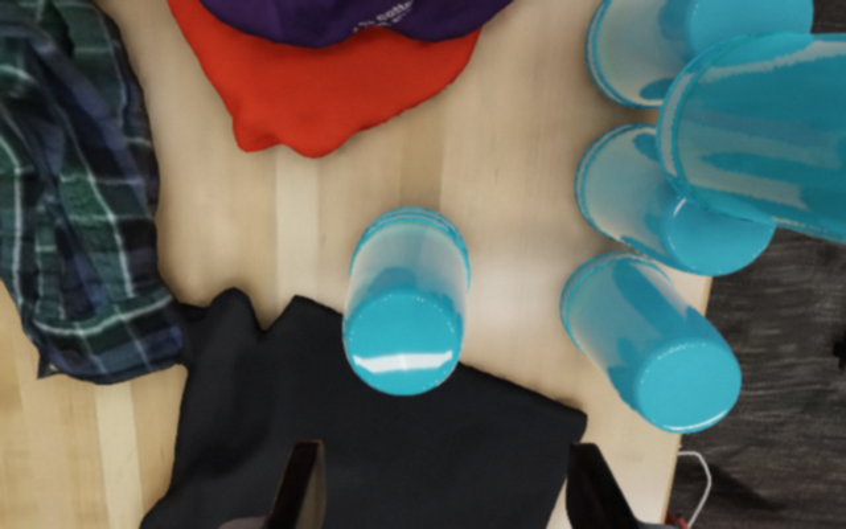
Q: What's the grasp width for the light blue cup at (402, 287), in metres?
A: 0.056 metres wide.
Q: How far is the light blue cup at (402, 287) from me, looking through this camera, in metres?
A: I'd estimate 0.254 metres.
